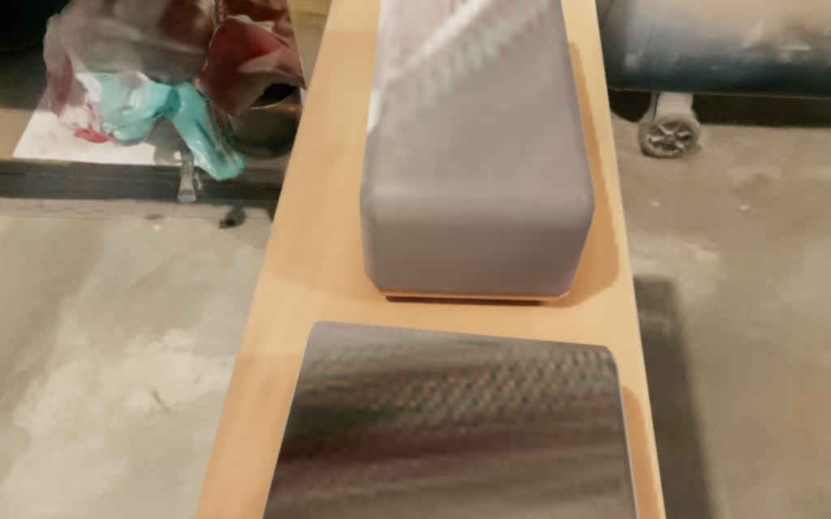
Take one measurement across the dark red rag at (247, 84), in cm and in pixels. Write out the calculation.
Actual size: about 15.5 cm
Edge pixels: (232, 116), (274, 33)
Size in pixels = sqrt((274 - 232)^2 + (116 - 33)^2) = 93 px
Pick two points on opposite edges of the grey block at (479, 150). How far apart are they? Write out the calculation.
Actual size: about 6.8 cm
Edge pixels: (364, 150), (587, 150)
Size in pixels = 587 - 364 = 223 px
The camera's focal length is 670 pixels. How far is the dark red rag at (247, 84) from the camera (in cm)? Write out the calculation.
Depth = focal length * actual size / size in pixels = 670 * 15.5 / 93 = 111.7 cm
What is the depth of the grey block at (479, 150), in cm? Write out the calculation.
Depth = focal length * actual size / size in pixels = 670 * 6.8 / 223 = 20.4 cm
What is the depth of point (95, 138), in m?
1.16
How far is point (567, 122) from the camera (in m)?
0.21
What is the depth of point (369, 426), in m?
0.15
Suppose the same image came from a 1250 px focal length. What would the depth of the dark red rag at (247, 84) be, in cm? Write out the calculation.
Depth = focal length * actual size / size in pixels = 1250 * 15.5 / 93 = 208.3 cm
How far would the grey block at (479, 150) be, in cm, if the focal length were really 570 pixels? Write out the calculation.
Depth = focal length * actual size / size in pixels = 570 * 6.8 / 223 = 17.4 cm
